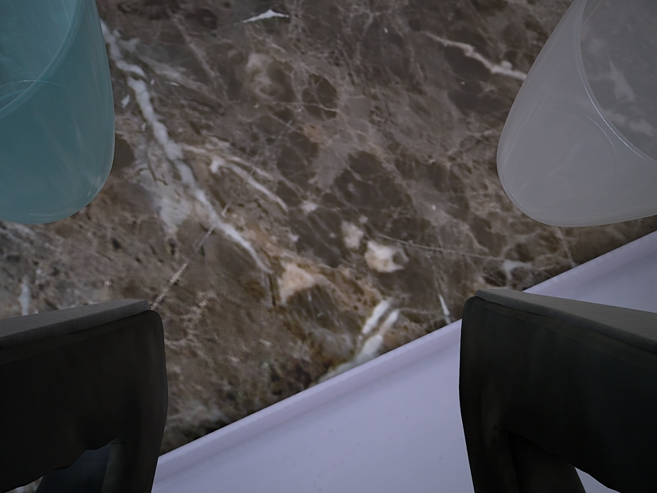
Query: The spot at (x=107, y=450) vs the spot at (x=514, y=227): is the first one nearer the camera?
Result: Yes.
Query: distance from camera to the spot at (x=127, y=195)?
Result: It's 0.271 meters away.
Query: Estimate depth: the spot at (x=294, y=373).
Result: 0.264 meters, roughly.
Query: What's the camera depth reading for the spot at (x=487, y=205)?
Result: It's about 0.288 meters away.
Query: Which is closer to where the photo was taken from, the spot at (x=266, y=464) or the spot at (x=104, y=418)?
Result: The spot at (x=104, y=418) is nearer.
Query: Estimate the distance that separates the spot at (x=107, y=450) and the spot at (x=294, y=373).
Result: The distance is about 0.196 meters.
